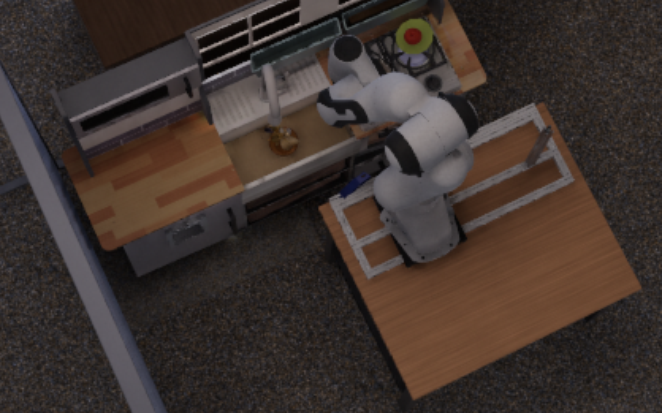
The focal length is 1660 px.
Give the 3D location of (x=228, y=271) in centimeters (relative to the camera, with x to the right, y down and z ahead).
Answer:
(-29.4, 18.7, 478.0)

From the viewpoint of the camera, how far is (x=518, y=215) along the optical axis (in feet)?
14.092

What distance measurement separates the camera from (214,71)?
4686mm

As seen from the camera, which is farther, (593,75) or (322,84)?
(593,75)

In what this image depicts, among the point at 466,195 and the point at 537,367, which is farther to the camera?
the point at 537,367

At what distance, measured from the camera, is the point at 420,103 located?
362.2 centimetres

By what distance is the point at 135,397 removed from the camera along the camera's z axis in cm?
345.4

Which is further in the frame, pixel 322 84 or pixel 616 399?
pixel 616 399

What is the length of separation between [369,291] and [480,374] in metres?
0.647

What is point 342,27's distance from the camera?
4334mm

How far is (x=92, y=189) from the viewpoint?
4.280 metres

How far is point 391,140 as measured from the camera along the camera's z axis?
11.755 ft

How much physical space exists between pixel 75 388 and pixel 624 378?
1565 millimetres

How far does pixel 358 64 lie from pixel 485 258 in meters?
0.678

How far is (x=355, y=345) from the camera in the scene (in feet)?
15.555

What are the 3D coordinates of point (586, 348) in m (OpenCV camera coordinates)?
(0.736, 0.410, 4.757)

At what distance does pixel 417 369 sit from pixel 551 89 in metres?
1.142
